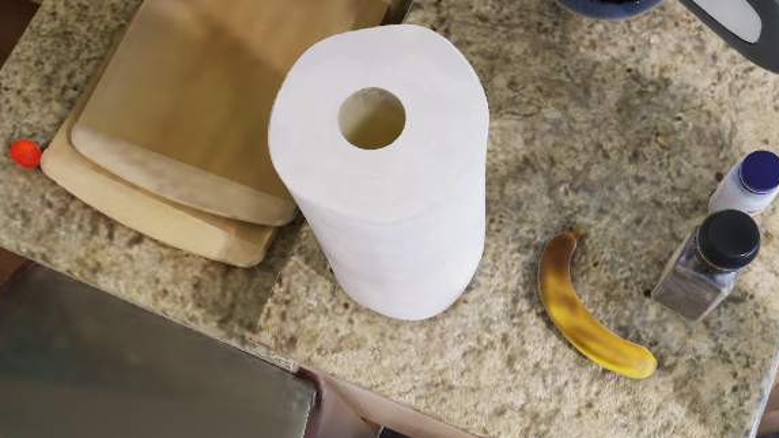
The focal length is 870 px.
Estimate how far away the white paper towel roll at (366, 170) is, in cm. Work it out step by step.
Real size ≈ 15.1 cm
Endpoints: (274, 167), (485, 174)
Size in the image = √((485 - 274)² + (174 - 167)²) = 211 px
Distance = focal length · real size / size in the image = 870 · 15.1 / 211 = 62.3 cm
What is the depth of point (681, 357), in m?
0.86
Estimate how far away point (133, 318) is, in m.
1.19
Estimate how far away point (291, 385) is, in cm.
116.4
